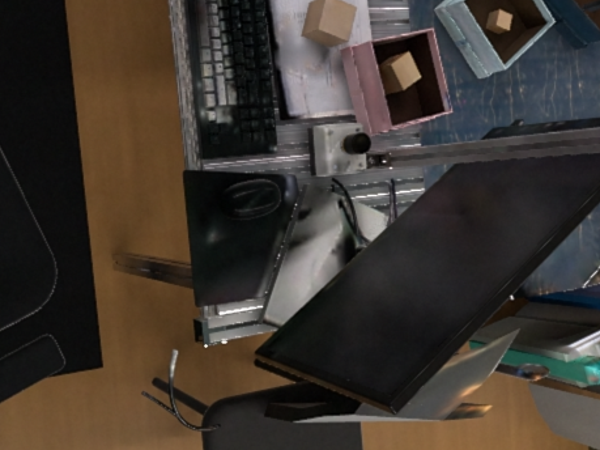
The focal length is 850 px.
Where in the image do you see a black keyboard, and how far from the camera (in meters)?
(239, 64), 1.342 meters

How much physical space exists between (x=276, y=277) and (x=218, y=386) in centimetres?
85.8

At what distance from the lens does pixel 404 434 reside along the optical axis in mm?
2433

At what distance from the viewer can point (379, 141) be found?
4.900 ft

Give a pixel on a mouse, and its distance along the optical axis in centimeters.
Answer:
(245, 198), 133.1 centimeters

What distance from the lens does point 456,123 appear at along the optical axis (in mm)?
1568

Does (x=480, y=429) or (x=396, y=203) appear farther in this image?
(x=480, y=429)

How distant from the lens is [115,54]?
6.618ft

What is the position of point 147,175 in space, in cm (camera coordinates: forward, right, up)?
(205.9, -37.4, 12.0)

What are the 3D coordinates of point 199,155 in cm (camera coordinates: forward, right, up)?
(133.1, -15.8, 11.0)

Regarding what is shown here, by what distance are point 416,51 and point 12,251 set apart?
0.778 m

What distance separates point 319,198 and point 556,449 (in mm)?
1664

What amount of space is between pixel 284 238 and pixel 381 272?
268 mm

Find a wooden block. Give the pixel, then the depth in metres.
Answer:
(333,32), 1.369 metres

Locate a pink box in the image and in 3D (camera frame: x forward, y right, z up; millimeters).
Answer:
[409, 103], at (1506, 190, 211)

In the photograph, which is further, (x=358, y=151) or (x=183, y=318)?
(x=183, y=318)

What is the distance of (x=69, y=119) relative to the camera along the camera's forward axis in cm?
196.2

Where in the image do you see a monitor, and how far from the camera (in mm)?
[477, 229], 1130 mm

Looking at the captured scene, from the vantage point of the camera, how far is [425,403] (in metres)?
1.614

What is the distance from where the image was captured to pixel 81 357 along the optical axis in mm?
1985

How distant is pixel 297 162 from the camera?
4.652 feet

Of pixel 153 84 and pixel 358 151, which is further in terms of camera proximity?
pixel 153 84
